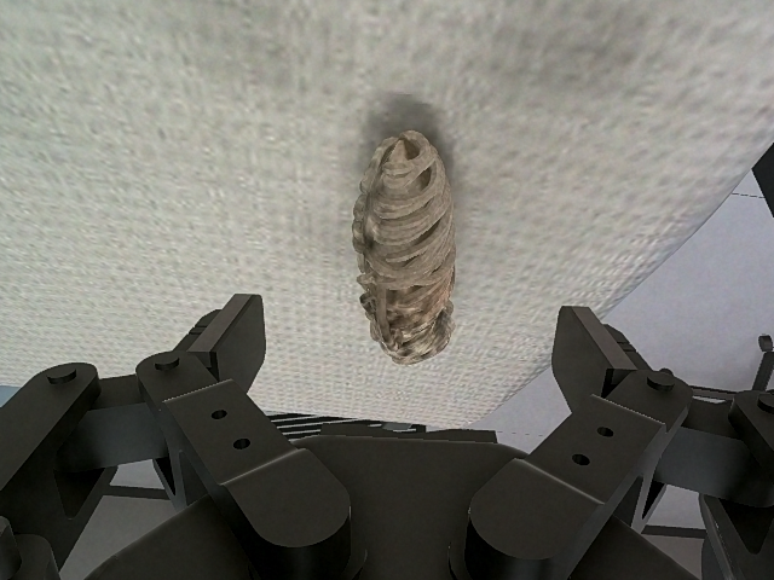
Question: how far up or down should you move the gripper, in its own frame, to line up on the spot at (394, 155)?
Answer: up 0.045 metres

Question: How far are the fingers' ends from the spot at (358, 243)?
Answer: 0.047 metres

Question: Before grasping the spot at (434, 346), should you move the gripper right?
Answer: yes

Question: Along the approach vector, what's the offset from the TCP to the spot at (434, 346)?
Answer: 0.083 metres

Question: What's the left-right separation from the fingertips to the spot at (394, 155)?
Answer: left 0.006 metres

